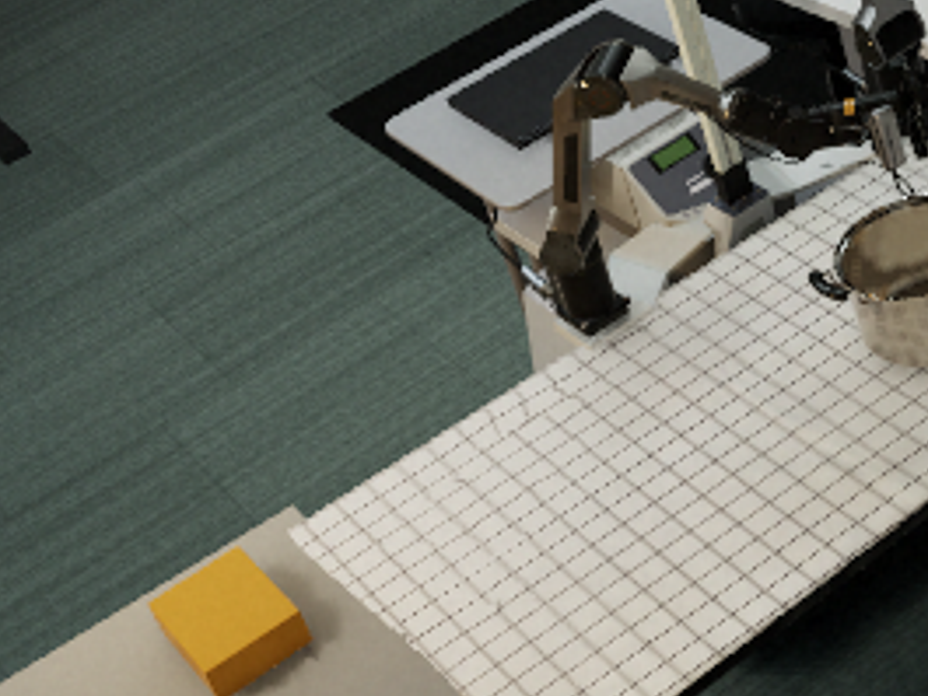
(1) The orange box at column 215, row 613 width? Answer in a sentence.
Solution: The breadth of the orange box at column 215, row 613 is about 0.4 feet.
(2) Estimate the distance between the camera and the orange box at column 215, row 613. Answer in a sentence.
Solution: Relative to the camera, the orange box at column 215, row 613 sits at a depth of 9.0 feet.
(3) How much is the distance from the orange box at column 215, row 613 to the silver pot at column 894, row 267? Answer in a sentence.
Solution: The vector from the orange box at column 215, row 613 to the silver pot at column 894, row 267 has a length of 3.2 feet.
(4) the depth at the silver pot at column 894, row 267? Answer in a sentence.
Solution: The range from the camera to the silver pot at column 894, row 267 is 10.0 feet.
